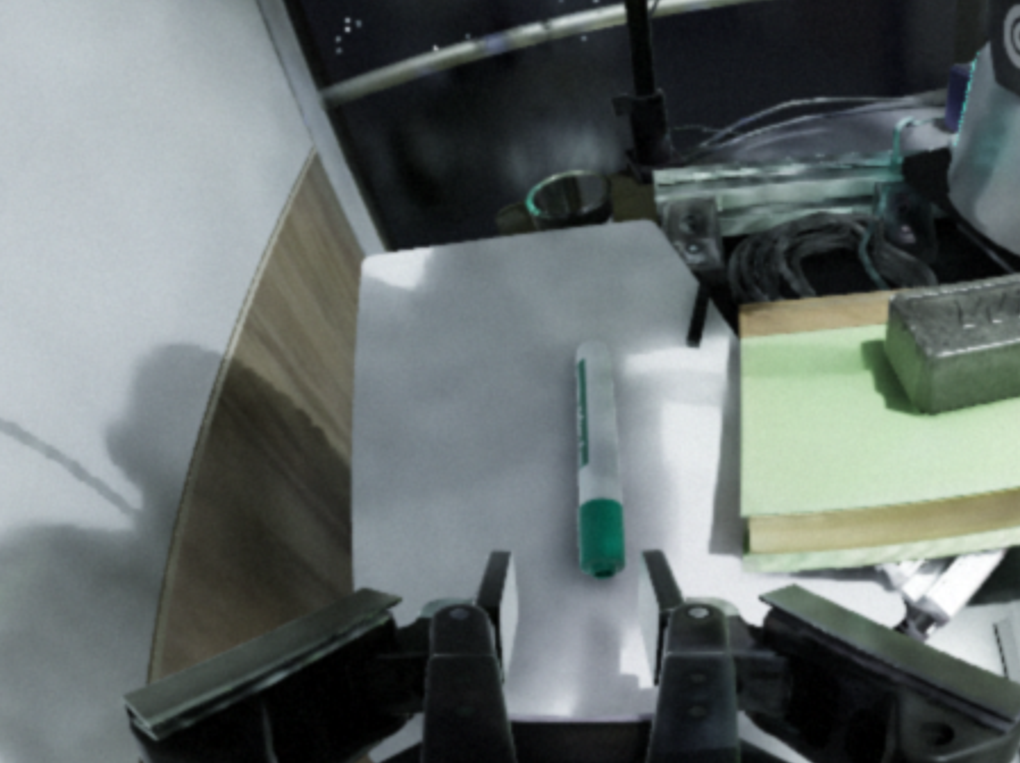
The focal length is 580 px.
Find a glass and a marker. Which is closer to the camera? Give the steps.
Glass: pixel (589, 187), depth: about 44.0 cm
Marker: pixel (603, 443), depth: about 22.3 cm
Compare the depths: 22.3 < 44.0
Closer to the camera: marker
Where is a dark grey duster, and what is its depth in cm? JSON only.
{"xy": [989, 337], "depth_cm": 17.6}
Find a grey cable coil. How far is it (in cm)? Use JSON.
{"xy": [893, 257], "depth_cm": 34.1}
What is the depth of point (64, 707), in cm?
14.8
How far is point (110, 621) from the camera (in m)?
0.206
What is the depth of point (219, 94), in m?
0.491
